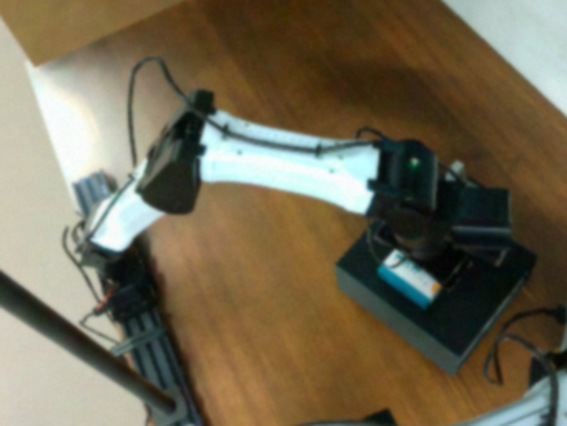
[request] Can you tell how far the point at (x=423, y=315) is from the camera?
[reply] Approx. 843 millimetres.
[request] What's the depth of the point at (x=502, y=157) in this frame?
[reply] Approx. 1041 millimetres.
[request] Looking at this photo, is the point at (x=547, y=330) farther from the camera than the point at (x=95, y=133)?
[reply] Nope.
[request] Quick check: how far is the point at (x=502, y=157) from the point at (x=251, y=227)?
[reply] Approx. 426 millimetres.
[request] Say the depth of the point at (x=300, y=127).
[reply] Approx. 1127 millimetres.
